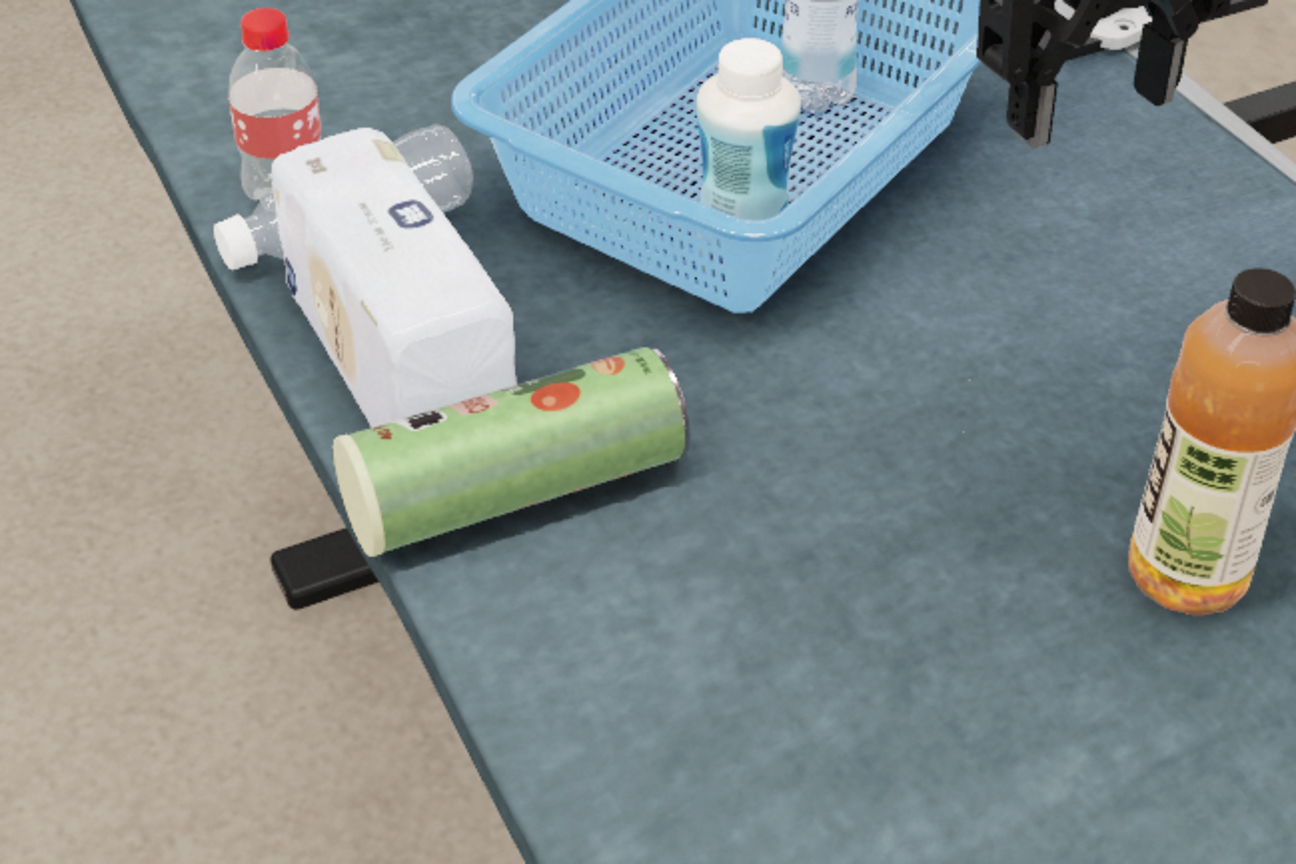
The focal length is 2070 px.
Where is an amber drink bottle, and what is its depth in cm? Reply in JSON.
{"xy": [1191, 503], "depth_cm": 109.2}
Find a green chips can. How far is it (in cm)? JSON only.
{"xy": [544, 420], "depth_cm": 117.7}
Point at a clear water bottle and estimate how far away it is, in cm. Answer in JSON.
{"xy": [809, 20], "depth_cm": 146.1}
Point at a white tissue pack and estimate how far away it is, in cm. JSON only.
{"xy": [412, 300], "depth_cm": 119.1}
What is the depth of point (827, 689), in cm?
110.9
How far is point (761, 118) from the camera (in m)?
1.26
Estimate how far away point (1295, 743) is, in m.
1.08
